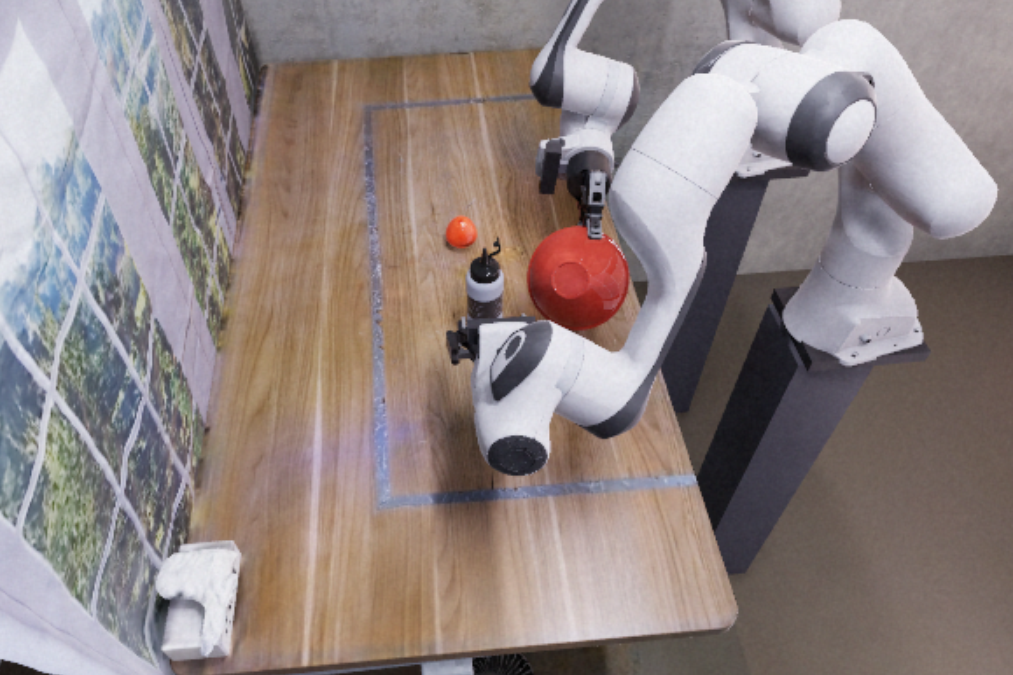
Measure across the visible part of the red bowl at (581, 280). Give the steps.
Physical span ≈ 16.2 cm
Edges: (533, 255), (624, 301)
Apparent span = √((624 − 533)² + (301 − 255)²) = 102 px
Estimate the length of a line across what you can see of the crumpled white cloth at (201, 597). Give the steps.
Physical span ≈ 9.7 cm
Edges: (155, 583), (227, 606)
Apparent span = √((227 − 155)² + (606 − 583)²) = 76 px
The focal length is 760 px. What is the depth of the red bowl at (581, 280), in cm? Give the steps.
Depth = focal length × physical span / apparent span = 760 × 16.2 / 102 = 120.7 cm
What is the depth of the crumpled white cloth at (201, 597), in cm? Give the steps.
Depth = focal length × physical span / apparent span = 760 × 9.7 / 76 = 97.0 cm
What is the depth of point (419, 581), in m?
1.033
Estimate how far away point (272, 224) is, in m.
1.516
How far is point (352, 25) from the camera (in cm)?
187.1
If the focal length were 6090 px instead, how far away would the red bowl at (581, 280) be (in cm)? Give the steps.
Depth = focal length × physical span / apparent span = 6090 × 16.2 / 102 = 967.2 cm
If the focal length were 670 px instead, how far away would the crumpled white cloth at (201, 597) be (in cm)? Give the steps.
Depth = focal length × physical span / apparent span = 670 × 9.7 / 76 = 85.5 cm
